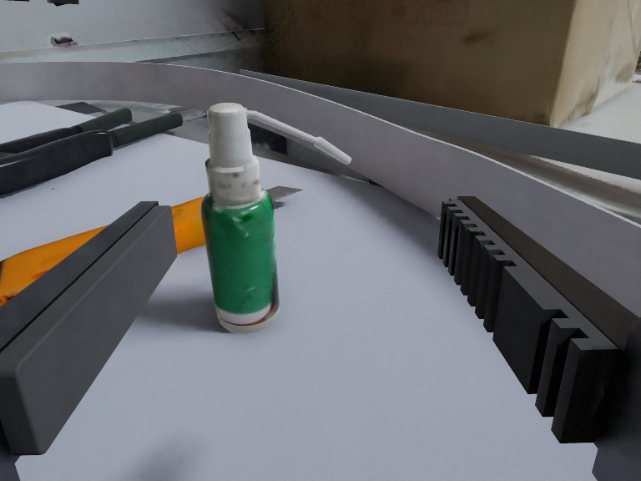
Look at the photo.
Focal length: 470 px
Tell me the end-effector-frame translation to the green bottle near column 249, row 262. 0.025 metres left, 0.046 metres down, 0.085 metres forward
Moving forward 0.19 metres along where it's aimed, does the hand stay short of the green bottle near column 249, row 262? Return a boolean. false
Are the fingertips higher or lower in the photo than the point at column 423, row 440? higher
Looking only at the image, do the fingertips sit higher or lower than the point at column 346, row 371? higher
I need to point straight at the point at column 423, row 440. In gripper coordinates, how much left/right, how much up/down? 0.039 metres right, 0.092 metres down
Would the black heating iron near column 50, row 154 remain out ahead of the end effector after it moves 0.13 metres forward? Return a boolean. true
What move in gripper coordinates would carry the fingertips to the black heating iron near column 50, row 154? 0.209 metres left, 0.039 metres down, 0.288 metres forward
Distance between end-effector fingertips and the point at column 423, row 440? 0.106 metres
